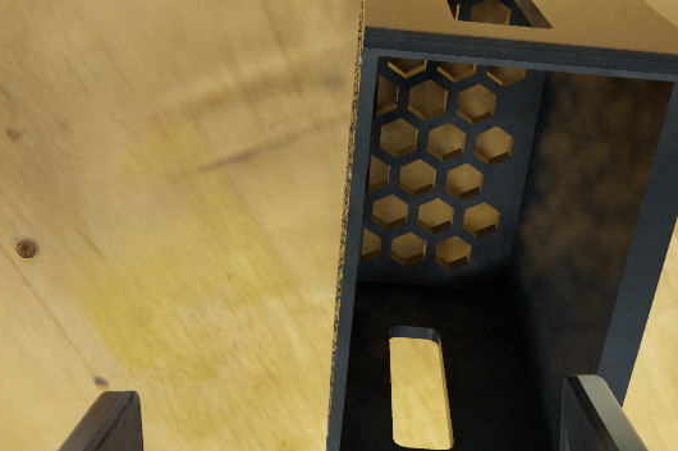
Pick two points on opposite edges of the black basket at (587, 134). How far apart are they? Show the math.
Physical size ≈ 7.9 cm
Opposite edges: (340, 235), (663, 263)
Size in pixels = √((663 − 340)² + (263 − 235)²) = 324 px
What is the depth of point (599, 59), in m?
0.196
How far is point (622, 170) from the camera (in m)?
0.228
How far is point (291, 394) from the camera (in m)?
0.405
